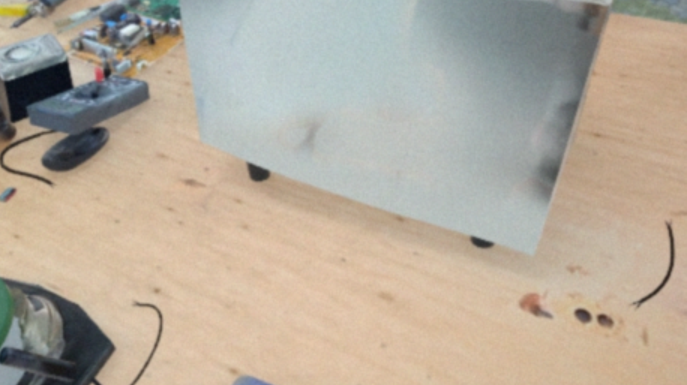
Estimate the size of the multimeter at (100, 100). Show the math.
Actual span ≈ 13.2 cm
Edge pixels: (37, 125), (148, 83)
Apparent span = √((148 − 37)² + (125 − 83)²) = 119 px
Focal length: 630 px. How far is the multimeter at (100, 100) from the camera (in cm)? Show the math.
Distance from the camera = focal length × actual span / apparent span = 630 × 13.2 / 119 = 69.9 cm
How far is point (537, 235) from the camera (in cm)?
46.5
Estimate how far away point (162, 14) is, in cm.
89.6
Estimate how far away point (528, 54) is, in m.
0.39
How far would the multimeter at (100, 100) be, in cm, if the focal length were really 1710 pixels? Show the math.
Distance from the camera = focal length × actual span / apparent span = 1710 × 13.2 / 119 = 189.7 cm
